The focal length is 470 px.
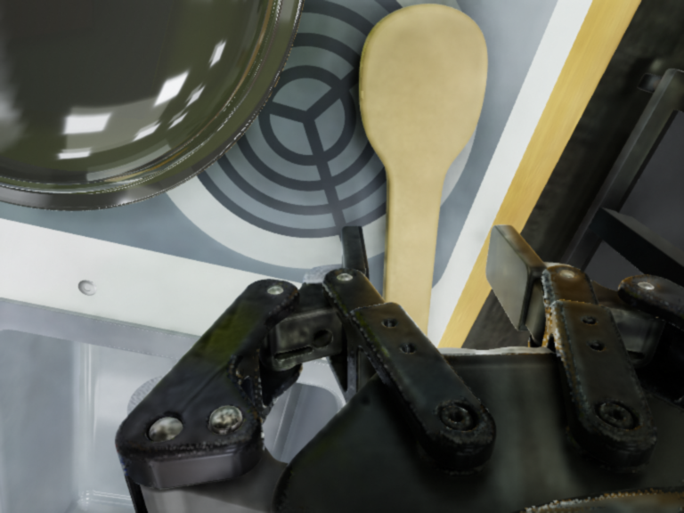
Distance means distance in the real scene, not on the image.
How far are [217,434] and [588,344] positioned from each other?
0.071 m

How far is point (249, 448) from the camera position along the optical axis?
0.254ft

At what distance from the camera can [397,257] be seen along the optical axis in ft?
0.569

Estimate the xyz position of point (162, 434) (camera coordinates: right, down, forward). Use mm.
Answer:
(-30, 29, 77)

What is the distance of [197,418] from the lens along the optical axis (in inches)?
3.15

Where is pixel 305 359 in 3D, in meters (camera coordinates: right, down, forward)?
(-0.010, 0.028, 0.126)

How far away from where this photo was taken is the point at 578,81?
64.0 cm

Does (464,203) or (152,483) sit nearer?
(152,483)

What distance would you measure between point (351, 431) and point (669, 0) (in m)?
1.174

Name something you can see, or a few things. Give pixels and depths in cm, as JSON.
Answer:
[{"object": "wooden utensil", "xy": [416, 87], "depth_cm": 14.6}]

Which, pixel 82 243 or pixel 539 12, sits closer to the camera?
pixel 539 12

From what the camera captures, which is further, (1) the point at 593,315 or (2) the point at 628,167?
(2) the point at 628,167

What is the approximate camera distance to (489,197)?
175mm

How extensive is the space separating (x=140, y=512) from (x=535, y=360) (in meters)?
0.081

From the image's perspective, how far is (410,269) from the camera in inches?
6.93

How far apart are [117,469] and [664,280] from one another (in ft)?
1.186

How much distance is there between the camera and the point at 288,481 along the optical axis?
72 mm

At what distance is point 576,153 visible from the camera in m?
1.047
